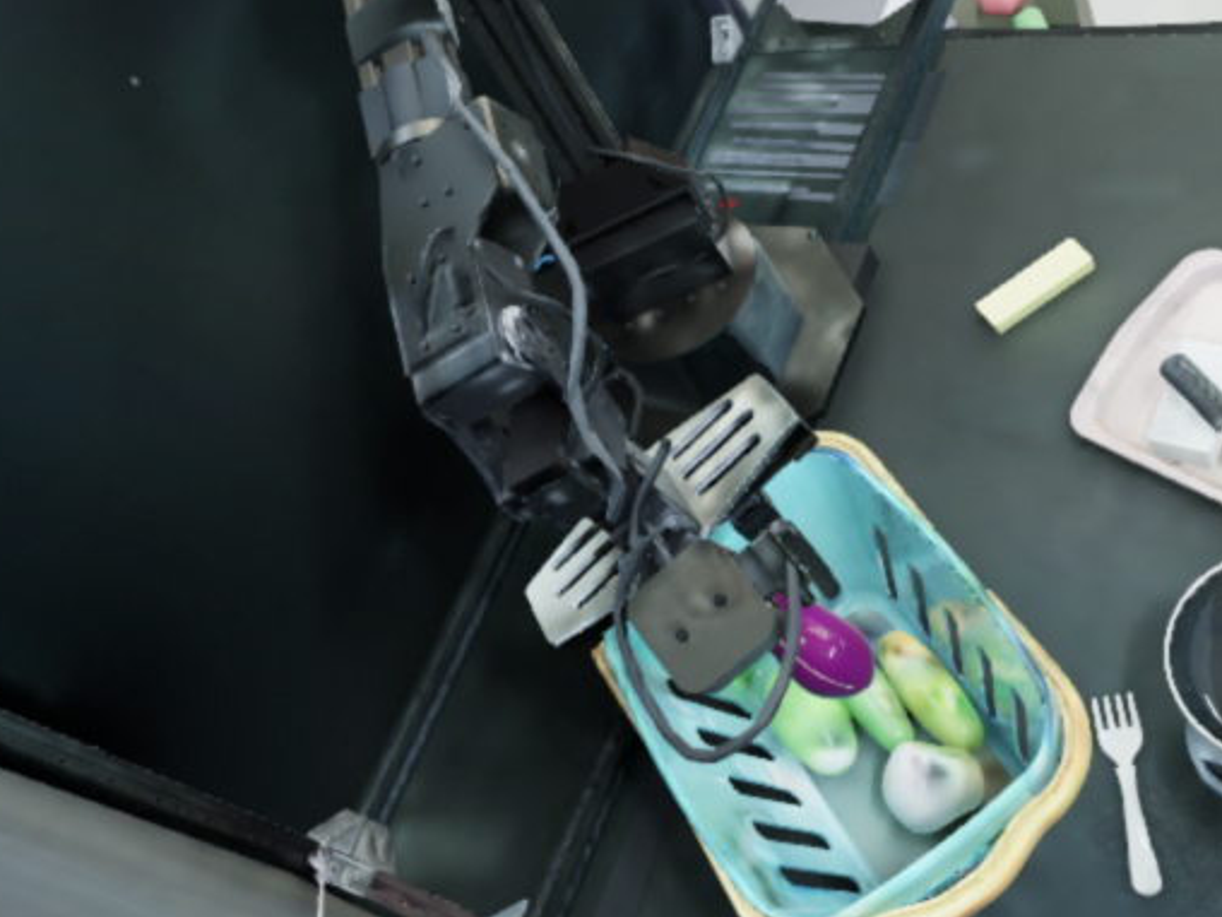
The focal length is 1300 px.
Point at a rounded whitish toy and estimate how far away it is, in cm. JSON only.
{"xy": [922, 783], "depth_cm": 69.5}
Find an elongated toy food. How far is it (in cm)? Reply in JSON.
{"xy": [951, 725], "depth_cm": 72.2}
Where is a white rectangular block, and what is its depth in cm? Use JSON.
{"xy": [1175, 429], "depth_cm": 74.8}
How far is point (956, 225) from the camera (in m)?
0.928
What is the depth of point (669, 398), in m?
0.888
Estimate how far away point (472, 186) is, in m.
0.508
